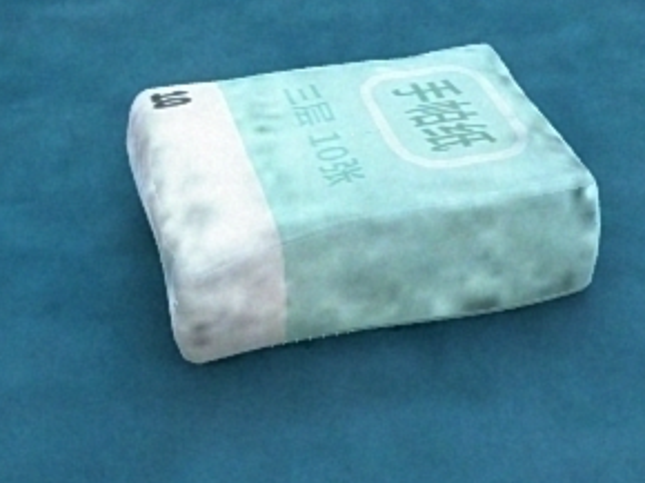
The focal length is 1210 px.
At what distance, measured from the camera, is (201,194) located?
0.204 m

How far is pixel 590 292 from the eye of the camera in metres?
0.224

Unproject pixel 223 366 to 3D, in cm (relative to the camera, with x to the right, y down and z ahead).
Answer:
(-1.7, 2.1, 20.9)

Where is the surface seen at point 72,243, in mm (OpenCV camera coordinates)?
(-48, 0, 234)

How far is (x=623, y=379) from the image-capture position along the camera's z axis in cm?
20.7

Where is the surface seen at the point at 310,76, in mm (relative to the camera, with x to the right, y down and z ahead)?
(-2, -32, 231)

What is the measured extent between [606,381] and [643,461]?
0.018 meters

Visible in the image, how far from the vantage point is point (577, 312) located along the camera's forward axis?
220 millimetres

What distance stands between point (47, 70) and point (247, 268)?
0.110 m

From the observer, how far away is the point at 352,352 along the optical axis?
8.34 inches

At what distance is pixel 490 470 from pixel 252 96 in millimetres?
82

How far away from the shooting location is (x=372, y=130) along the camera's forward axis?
0.218m

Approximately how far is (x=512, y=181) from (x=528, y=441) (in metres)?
0.044

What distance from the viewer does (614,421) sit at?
0.200m

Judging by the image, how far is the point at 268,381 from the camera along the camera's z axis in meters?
0.207

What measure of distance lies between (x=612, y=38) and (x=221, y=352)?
0.143 metres

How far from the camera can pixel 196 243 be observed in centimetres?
19.5
